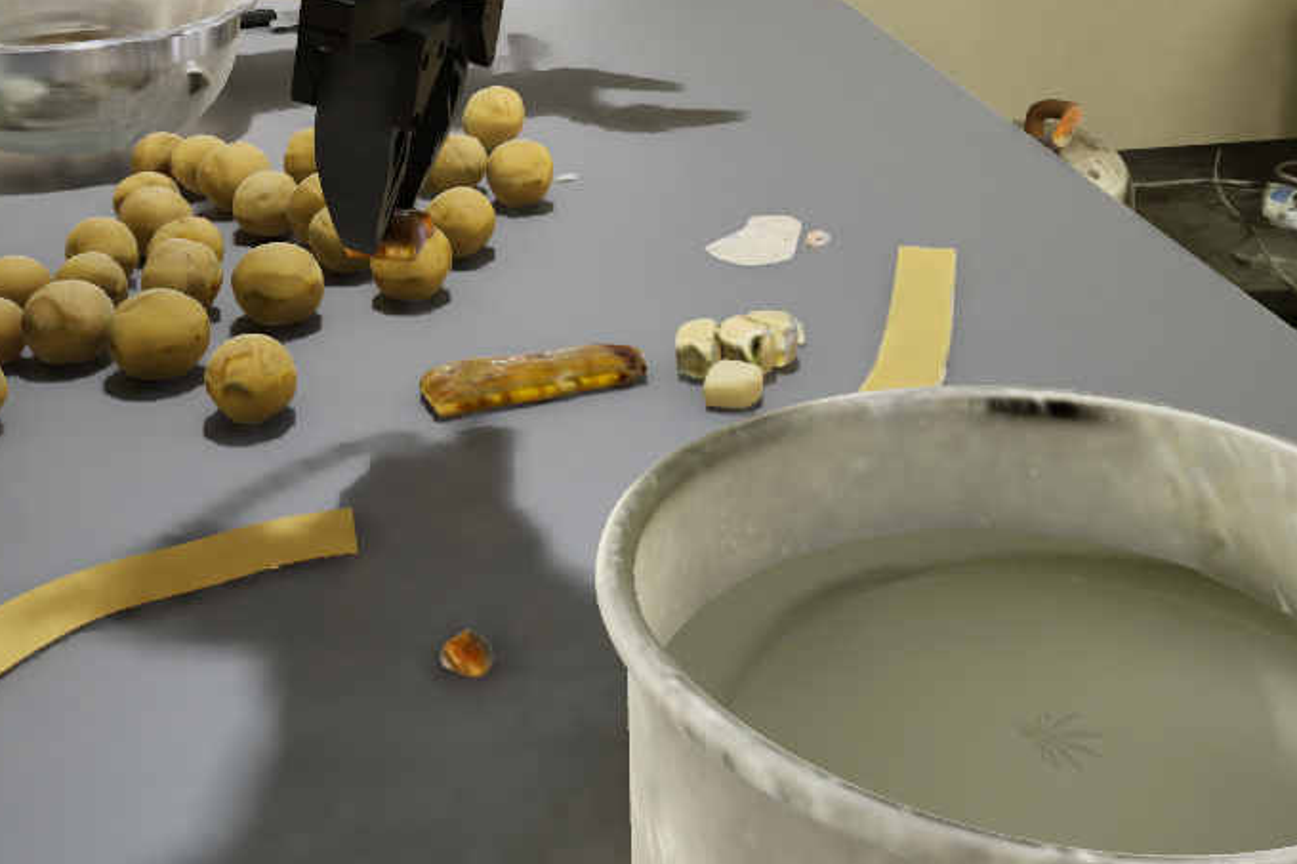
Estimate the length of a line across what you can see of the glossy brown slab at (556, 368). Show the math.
True span ~ 8.5 cm
Opposite edges: (423, 393), (642, 353)
Span in the image = sqrt((642 - 423)**2 + (393 - 353)**2) = 223 px
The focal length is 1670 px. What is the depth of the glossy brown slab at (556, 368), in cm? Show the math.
Distance from the camera = focal length * true span / span in the image = 1670 * 8.5 / 223 = 63.7 cm
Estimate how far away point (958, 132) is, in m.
0.923
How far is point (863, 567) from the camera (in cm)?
41.5
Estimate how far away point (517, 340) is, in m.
0.670
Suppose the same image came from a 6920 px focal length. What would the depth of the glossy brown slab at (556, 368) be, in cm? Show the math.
Distance from the camera = focal length * true span / span in the image = 6920 * 8.5 / 223 = 263.8 cm
